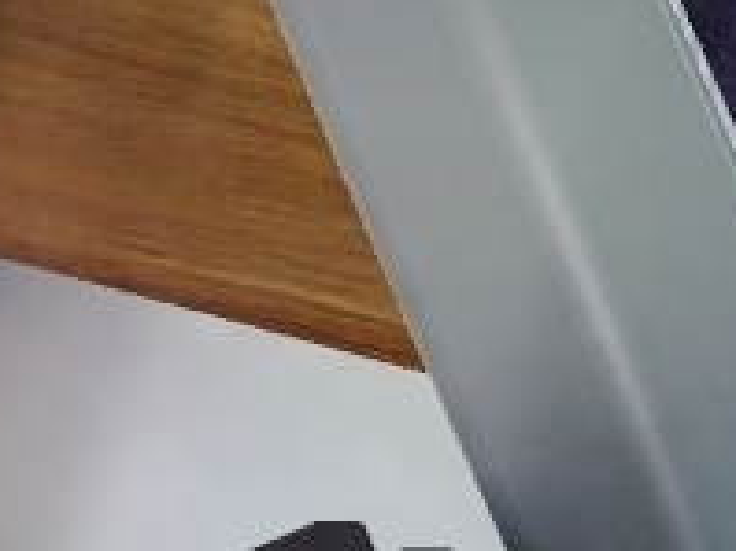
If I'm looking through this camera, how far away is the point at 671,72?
Depth: 153 millimetres.

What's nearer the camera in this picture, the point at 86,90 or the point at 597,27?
The point at 597,27 is in front.

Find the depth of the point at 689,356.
Looks like 154 millimetres.

